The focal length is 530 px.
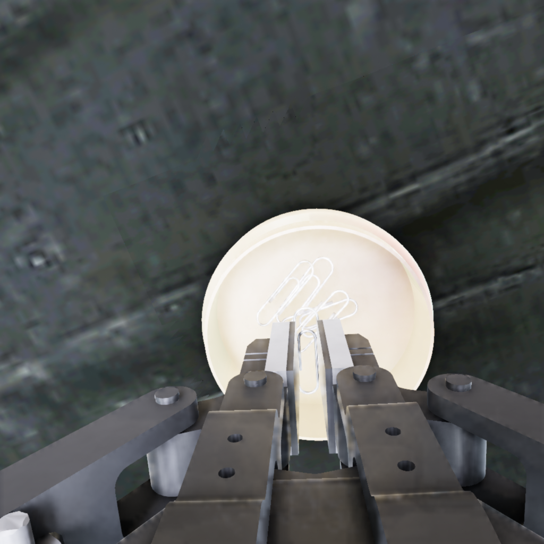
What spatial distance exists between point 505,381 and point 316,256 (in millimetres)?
83

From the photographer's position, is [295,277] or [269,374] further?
[295,277]

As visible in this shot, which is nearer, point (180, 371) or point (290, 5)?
point (290, 5)

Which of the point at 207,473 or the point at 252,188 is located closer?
the point at 207,473

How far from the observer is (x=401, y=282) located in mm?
182

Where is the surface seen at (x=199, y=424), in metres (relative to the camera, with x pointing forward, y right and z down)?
(0.109, -0.015, 0.031)

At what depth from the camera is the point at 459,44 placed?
6.46 inches

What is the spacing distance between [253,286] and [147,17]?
0.092 meters

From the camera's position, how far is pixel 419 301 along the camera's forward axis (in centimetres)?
17.3

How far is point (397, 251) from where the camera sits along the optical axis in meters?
0.166

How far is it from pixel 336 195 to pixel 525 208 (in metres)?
0.063

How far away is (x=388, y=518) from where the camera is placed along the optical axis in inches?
2.42

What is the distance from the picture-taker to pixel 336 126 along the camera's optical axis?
0.172 m

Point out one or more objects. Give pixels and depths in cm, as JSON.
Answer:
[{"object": "paper clip", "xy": [312, 332], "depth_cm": 15.8}]

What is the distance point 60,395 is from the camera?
0.200 meters

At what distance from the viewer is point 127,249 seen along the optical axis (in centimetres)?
18.5

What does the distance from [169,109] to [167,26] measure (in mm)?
25

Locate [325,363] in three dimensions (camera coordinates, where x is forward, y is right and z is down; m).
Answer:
(0.125, 0.013, 0.021)
